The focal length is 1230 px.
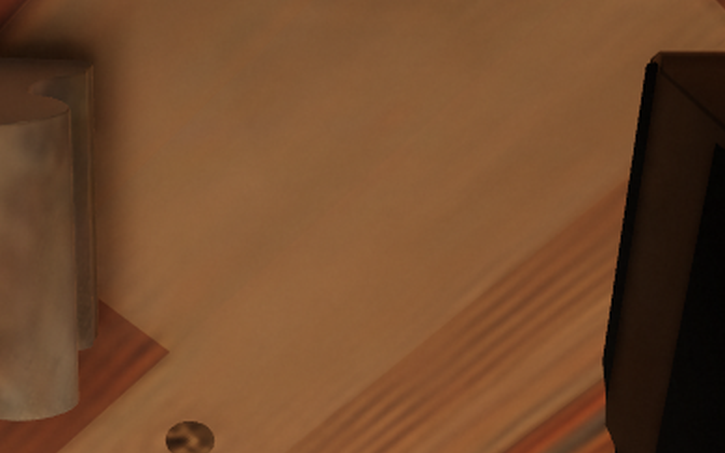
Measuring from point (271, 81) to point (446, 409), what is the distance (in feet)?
0.241

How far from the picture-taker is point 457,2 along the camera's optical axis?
0.190 metres

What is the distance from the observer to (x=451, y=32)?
0.192 meters

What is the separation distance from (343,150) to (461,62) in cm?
2.4

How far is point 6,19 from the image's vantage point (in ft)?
0.607

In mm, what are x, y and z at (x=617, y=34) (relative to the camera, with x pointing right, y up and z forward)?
(40, 30, 195)

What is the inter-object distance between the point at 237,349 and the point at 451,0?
2.90 inches

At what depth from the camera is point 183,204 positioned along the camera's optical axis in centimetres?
20.4

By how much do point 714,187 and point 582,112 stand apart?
14.5 cm

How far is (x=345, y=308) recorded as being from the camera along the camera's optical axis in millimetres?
217

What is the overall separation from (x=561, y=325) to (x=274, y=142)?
6.3 centimetres

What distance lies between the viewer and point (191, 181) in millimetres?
202

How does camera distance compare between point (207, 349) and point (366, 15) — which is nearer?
point (366, 15)

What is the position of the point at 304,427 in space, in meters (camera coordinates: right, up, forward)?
(-0.011, -0.037, 0.230)

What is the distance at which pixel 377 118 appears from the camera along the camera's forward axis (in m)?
0.199

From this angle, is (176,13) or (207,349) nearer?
(176,13)

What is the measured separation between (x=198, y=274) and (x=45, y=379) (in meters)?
0.035

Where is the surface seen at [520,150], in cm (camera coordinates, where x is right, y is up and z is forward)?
(2.6, 1.3, 20.4)

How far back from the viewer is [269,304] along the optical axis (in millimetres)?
215

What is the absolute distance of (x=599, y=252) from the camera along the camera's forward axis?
21.5cm
